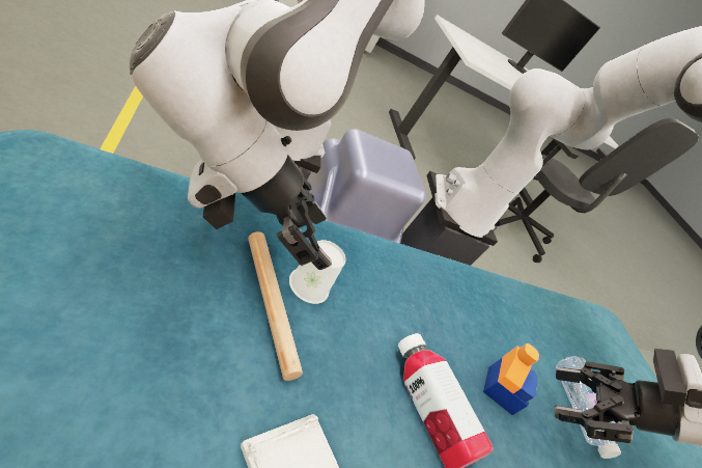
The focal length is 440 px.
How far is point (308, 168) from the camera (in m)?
0.951
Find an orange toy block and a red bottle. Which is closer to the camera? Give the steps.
Orange toy block: pixel (512, 362), depth ≈ 74.0 cm
Red bottle: pixel (456, 442), depth ≈ 59.9 cm
Comparison: 59.9 < 74.0
Answer: red bottle
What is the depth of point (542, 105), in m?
0.884
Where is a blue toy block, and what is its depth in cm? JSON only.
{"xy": [520, 403], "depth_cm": 74.0}
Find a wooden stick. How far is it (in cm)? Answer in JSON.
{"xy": [276, 323], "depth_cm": 61.4}
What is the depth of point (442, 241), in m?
1.110
